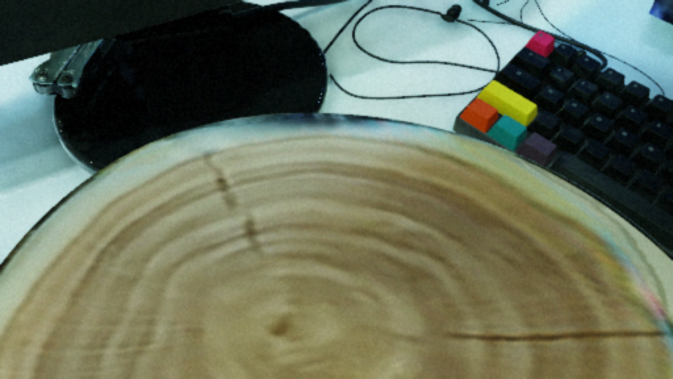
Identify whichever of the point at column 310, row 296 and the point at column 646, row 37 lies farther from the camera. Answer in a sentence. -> Between the point at column 310, row 296 and the point at column 646, row 37, the one lying at greater depth is the point at column 646, row 37.
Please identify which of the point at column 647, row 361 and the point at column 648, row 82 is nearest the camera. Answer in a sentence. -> In the comparison between the point at column 647, row 361 and the point at column 648, row 82, the closer to the camera is the point at column 647, row 361.
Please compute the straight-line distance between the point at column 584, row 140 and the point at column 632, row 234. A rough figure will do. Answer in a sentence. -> Taking depth into account, the point at column 584, row 140 and the point at column 632, row 234 are 10 cm apart.
